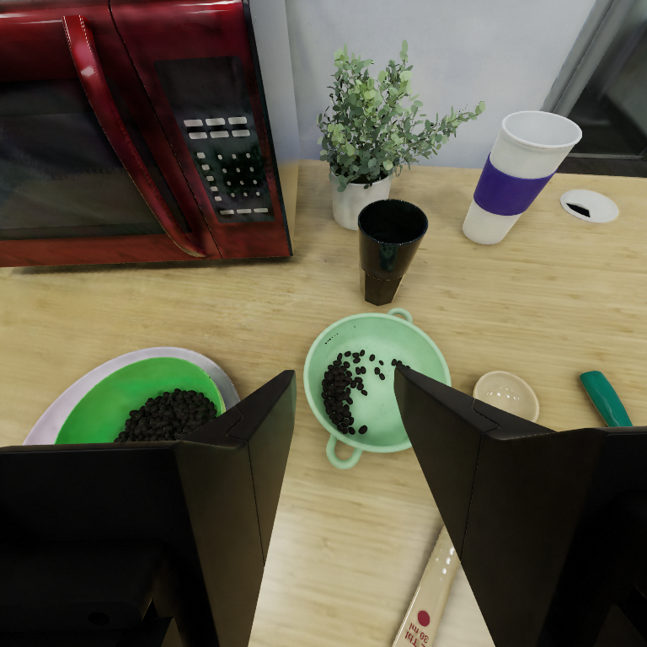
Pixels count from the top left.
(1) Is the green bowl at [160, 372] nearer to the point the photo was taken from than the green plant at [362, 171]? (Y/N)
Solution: Y
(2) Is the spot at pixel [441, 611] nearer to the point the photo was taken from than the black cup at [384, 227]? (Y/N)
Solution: Y
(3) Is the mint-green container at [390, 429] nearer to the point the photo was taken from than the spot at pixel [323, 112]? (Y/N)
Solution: Y
